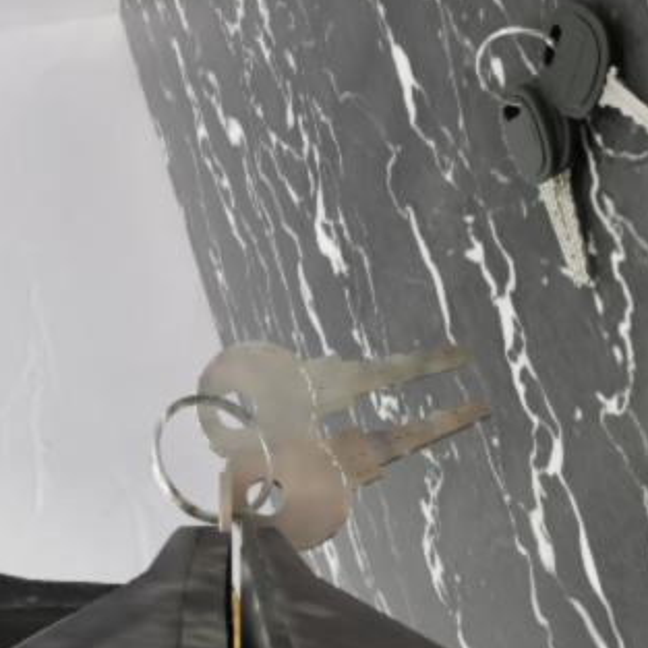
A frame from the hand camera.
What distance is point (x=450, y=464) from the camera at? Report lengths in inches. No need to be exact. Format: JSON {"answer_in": 18}
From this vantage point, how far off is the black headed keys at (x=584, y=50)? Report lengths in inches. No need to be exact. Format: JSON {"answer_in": 12}
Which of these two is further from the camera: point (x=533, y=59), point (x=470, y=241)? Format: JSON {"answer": "point (x=470, y=241)"}
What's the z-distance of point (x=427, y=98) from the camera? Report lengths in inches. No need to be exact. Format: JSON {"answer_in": 16}
